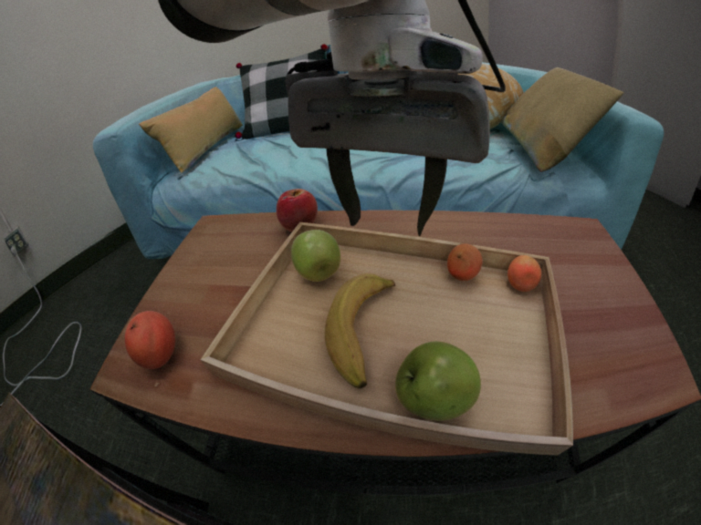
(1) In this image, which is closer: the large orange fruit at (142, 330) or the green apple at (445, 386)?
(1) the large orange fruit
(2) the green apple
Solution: (2) the green apple
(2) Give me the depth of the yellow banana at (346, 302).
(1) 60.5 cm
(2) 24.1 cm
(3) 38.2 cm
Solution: (3) 38.2 cm
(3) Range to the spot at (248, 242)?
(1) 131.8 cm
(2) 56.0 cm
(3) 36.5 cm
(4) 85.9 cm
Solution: (2) 56.0 cm
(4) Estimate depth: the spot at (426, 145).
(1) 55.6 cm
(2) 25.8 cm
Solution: (2) 25.8 cm
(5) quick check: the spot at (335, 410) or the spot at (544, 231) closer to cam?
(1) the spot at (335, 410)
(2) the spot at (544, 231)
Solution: (1) the spot at (335, 410)
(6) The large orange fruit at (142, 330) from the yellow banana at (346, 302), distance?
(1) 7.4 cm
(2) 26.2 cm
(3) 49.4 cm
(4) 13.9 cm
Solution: (2) 26.2 cm
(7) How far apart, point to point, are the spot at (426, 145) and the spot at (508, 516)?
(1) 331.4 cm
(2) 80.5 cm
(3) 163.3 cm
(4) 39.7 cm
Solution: (2) 80.5 cm
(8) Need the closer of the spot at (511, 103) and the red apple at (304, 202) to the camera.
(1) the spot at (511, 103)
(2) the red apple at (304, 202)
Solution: (2) the red apple at (304, 202)
